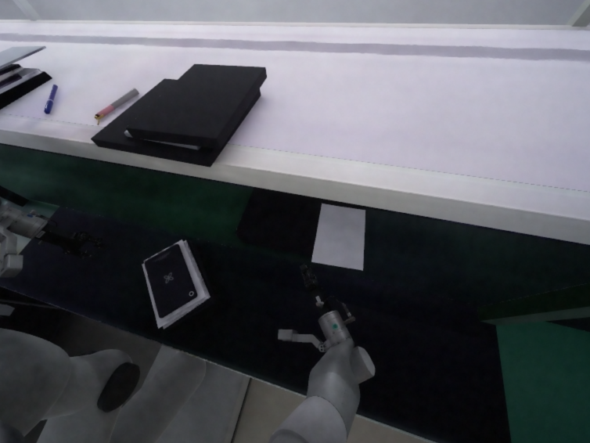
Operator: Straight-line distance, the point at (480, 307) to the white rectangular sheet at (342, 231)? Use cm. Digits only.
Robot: 45.5
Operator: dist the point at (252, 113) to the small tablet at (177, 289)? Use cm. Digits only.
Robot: 56.0
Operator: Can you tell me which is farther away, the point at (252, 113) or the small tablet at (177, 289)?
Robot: small tablet at (177, 289)
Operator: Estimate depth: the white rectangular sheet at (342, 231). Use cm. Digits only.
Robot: 73.7
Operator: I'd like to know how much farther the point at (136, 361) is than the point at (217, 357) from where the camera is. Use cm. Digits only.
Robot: 67.7
